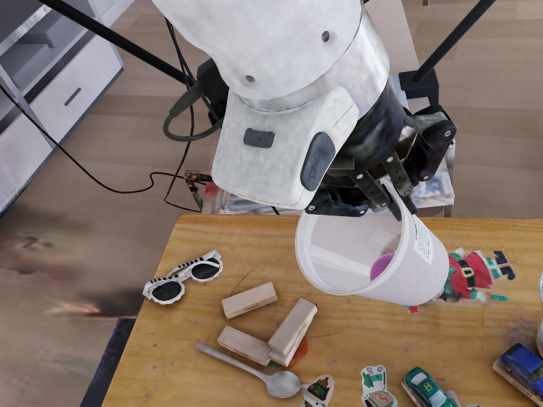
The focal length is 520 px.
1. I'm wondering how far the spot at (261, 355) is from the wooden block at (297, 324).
Approximately 6.0 cm.
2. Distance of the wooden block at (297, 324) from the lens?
Approximately 66.3 cm.
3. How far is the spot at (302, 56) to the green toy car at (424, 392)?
Approximately 44.7 cm.
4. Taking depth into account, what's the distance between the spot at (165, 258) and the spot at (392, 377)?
Approximately 39.3 cm.
